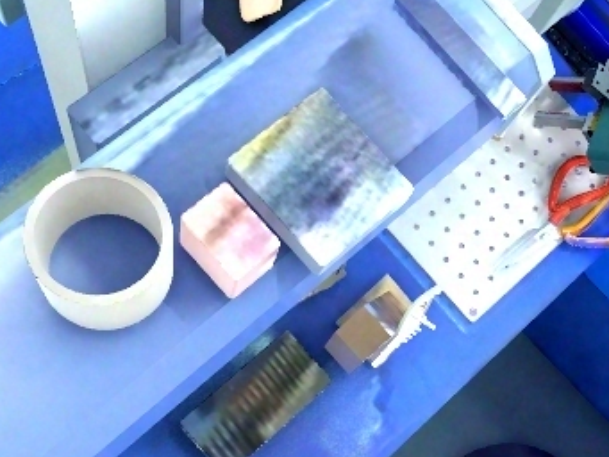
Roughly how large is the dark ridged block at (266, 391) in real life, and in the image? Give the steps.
Physical span ≈ 13.9 cm
Edges: (201, 450), (308, 355)
Apparent span = √((308 - 201)² + (450 - 355)²) = 143 px
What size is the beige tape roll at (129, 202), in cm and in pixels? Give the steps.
Physical span ≈ 8.3 cm
Edges: (23, 249), (173, 249)
Apparent span = 173 - 23 = 150 px
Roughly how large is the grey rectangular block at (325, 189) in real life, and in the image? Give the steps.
Physical span ≈ 9.8 cm
Edges: (269, 126), (367, 235)
Apparent span = √((367 - 269)² + (235 - 126)²) = 147 px
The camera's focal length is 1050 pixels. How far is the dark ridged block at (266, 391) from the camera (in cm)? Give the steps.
Distance = focal length · physical span / apparent span = 1050 · 13.9 / 143 = 102.1 cm
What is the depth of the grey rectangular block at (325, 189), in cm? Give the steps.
Distance = focal length · physical span / apparent span = 1050 · 9.8 / 147 = 70.0 cm
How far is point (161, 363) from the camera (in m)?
0.683
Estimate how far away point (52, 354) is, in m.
0.667
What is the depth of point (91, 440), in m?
0.670
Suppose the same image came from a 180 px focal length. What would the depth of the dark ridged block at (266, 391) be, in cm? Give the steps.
Distance = focal length · physical span / apparent span = 180 · 13.9 / 143 = 17.5 cm
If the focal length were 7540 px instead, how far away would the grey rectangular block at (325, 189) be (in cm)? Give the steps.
Distance = focal length · physical span / apparent span = 7540 · 9.8 / 147 = 502.7 cm
